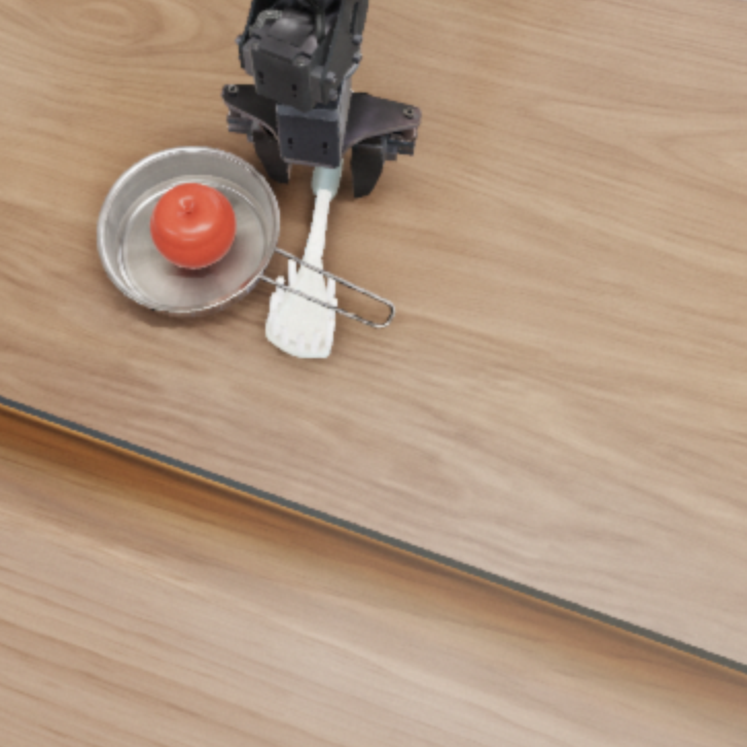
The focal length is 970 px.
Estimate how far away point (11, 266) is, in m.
0.537
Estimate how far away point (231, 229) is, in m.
0.506
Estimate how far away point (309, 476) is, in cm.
47.5
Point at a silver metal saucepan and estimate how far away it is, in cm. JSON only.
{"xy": [157, 285], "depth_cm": 52.4}
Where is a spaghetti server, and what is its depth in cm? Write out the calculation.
Pixel: (287, 326)
Opposite edges: (269, 314), (333, 340)
Span in pixels = √((333 - 269)² + (340 - 314)²) = 69 px
Actual span ≈ 3.4 cm
Depth = focal length × actual span / span in pixels = 970 × 3.4 / 69 = 47.8 cm
